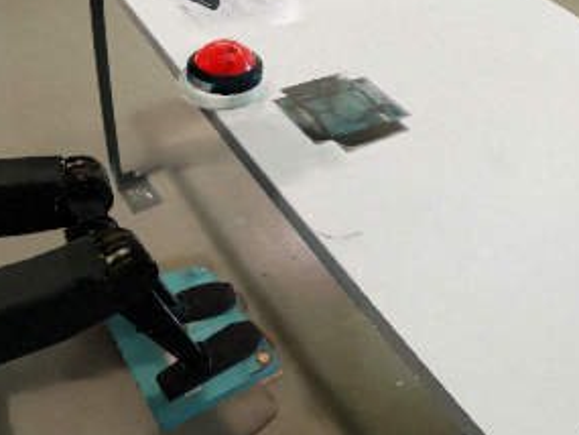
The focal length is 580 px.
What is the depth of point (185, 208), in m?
1.60
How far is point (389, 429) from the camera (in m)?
1.16
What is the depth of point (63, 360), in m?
1.19
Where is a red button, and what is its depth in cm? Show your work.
Position in the image: (222, 68)
Endpoints: (220, 39), (220, 109)
Apparent span = 109 − 39 = 70 px
Physical span ≈ 9.2 cm
Depth = focal length × physical span / apparent span = 580 × 9.2 / 70 = 76.2 cm
